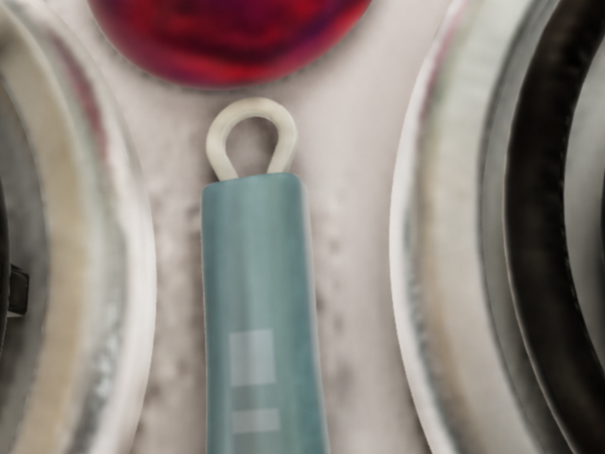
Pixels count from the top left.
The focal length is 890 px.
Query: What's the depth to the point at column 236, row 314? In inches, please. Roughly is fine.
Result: 4in
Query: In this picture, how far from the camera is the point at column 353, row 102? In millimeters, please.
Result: 127mm
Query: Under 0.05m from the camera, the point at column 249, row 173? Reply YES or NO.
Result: NO
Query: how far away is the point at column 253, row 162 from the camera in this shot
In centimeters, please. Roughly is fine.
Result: 13cm
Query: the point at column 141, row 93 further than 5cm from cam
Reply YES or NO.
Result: YES
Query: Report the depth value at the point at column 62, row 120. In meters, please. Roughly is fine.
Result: 0.12m
